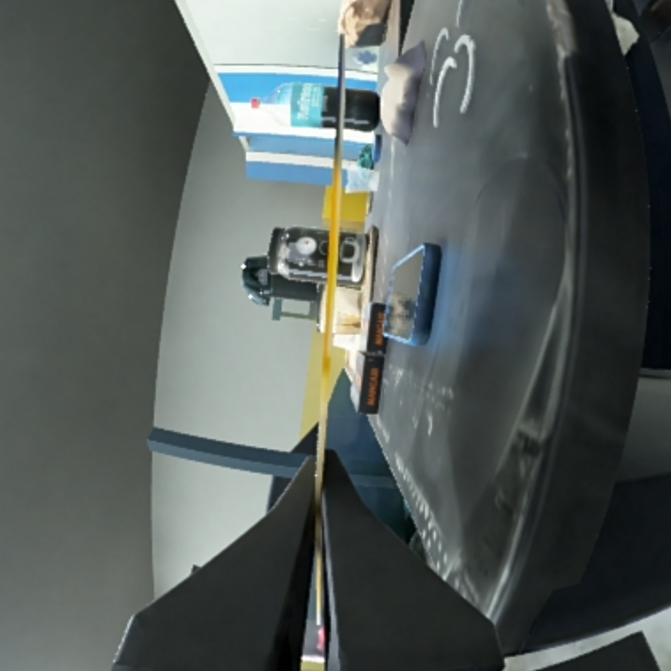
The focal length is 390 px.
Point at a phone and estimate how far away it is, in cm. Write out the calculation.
Pixel: (422, 268)
Edge pixels: (404, 343), (420, 244)
Size in pixels = sqrt((420 - 404)**2 + (343 - 244)**2) = 100 px
Physical size ~ 7.9 cm
Distance from the camera = focal length * physical size / size in pixels = 390 * 7.9 / 100 = 30.8 cm
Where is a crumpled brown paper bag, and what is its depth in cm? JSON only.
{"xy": [363, 4], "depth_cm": 73.4}
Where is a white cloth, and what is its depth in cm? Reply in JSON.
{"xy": [395, 114], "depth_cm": 43.9}
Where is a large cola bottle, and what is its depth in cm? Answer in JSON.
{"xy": [310, 114], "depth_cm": 87.4}
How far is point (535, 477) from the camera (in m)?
0.106
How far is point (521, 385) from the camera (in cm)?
13.2
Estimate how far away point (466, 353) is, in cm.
19.9
